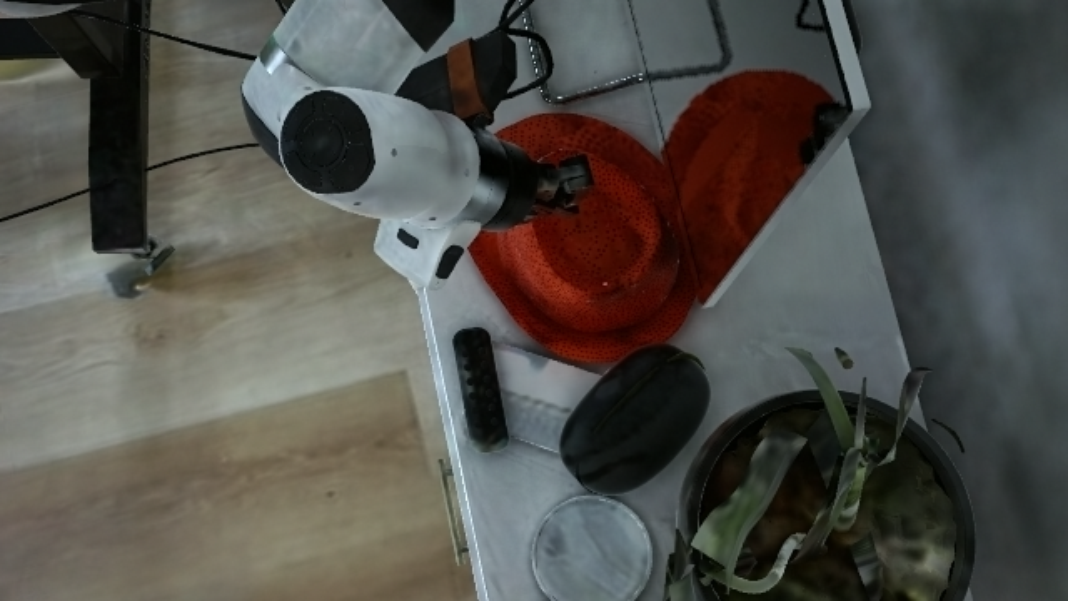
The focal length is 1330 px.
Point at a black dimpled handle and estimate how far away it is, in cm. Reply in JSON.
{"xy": [473, 351], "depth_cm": 128.9}
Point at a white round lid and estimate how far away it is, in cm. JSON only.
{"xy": [574, 550], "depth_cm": 126.7}
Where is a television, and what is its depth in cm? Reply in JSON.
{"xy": [771, 62], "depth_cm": 84.5}
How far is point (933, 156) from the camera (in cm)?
135.1
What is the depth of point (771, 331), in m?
1.309
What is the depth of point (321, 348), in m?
1.931
